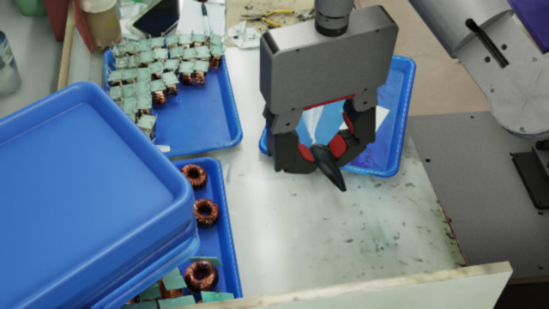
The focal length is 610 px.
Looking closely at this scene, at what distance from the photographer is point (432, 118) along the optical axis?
5.364ft

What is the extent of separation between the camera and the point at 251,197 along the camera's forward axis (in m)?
1.035

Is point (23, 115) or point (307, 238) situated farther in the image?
point (307, 238)

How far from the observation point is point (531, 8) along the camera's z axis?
8.343 feet

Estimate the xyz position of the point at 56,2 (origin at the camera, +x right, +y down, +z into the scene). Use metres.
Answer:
(-0.451, -0.315, 1.255)

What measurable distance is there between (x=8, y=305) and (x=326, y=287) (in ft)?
1.227

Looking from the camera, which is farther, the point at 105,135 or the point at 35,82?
the point at 35,82

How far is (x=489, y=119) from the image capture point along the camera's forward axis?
163.0 centimetres

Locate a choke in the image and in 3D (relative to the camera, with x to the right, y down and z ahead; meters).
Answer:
(142, 101), at (-0.245, -0.098, 1.130)

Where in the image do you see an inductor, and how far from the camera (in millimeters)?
(211, 282), 887 millimeters

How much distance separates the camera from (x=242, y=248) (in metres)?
0.966

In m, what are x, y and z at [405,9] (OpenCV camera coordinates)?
(0.577, -0.637, 2.677)

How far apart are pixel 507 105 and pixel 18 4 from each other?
3.810ft

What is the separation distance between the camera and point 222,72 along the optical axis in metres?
1.219

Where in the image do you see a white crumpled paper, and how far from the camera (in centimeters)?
(249, 37), 131.9 centimeters

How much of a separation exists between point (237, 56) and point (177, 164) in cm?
34.3

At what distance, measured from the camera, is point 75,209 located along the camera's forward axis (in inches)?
28.24

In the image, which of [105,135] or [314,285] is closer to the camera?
[105,135]

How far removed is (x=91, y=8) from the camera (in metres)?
1.195

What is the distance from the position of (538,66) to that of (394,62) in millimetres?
691
